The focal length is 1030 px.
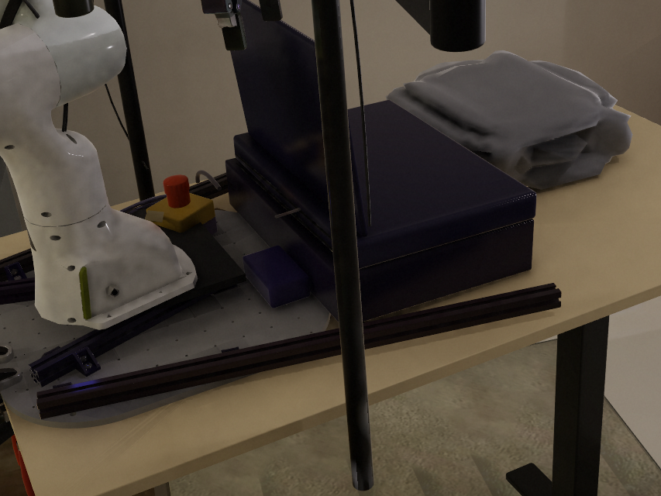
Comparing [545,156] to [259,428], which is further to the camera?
[545,156]

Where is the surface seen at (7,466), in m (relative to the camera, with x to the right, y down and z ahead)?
(-0.850, 0.574, 2.680)

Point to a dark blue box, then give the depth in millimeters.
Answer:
(289, 288), 1408 millimeters

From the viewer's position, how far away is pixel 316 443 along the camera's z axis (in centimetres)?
265.4

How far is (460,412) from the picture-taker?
271.7cm

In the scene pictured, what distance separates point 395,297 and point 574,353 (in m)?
0.809

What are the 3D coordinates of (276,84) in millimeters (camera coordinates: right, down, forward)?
(-75, -225, 1416)

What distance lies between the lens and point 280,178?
1.486m

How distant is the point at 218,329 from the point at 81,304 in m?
0.183

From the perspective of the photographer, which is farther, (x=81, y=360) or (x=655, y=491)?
(x=655, y=491)

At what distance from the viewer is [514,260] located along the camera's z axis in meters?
1.441

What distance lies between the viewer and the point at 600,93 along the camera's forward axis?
176.5 centimetres

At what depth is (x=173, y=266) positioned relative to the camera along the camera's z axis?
55.01 inches

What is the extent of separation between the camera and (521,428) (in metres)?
2.646

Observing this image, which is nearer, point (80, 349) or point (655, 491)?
point (80, 349)

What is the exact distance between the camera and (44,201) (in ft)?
4.179

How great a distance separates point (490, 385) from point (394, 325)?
61.38 inches

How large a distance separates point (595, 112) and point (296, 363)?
28.24 inches
